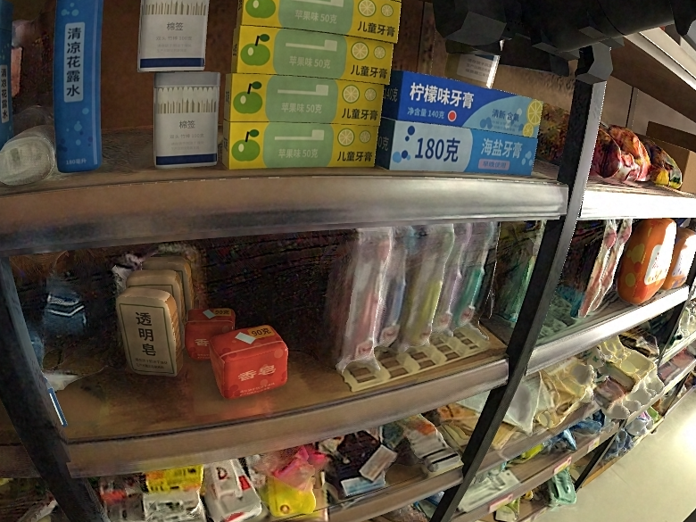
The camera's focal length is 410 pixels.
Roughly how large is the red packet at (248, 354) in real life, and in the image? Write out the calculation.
Actual size ≈ 8.1 cm
Edge pixels: (243, 328), (257, 393)
Size in the image = √((257 - 243)² + (393 - 328)²) = 66 px
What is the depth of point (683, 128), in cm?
127.3
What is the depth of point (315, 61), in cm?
32.8
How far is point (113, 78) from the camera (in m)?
0.558
